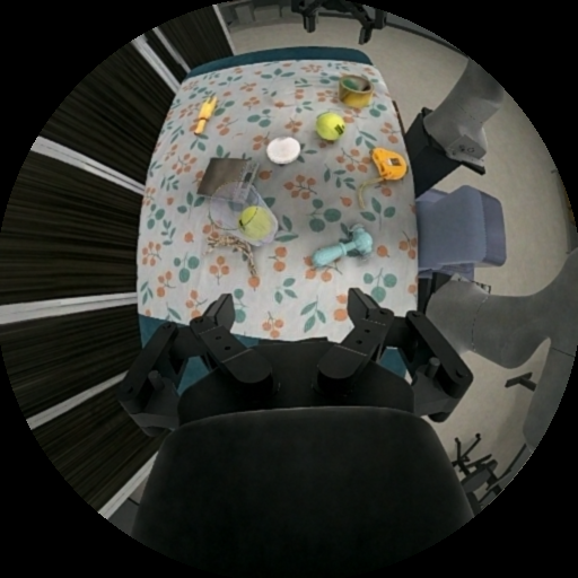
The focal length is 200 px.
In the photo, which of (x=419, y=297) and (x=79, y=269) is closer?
(x=419, y=297)

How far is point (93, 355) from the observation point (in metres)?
0.545

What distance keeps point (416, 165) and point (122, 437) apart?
1.338m

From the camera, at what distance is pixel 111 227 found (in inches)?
23.56

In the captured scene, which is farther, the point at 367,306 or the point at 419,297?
the point at 419,297

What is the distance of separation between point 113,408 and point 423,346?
1.050m

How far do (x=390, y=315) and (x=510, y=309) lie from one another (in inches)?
10.21

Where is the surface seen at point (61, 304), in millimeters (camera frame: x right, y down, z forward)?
(-758, 51, 364)

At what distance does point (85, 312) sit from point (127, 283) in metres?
0.264

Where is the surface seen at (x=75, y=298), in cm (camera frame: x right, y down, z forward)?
(-75.6, 3.4, 42.8)

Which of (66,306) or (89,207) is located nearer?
(66,306)

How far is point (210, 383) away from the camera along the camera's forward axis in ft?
0.204

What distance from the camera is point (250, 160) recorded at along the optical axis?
388 millimetres

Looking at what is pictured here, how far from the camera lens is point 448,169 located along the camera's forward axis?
408 mm

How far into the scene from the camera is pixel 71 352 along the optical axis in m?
0.424

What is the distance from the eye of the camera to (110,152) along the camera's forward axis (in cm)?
46.3

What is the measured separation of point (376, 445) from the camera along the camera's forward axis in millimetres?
20
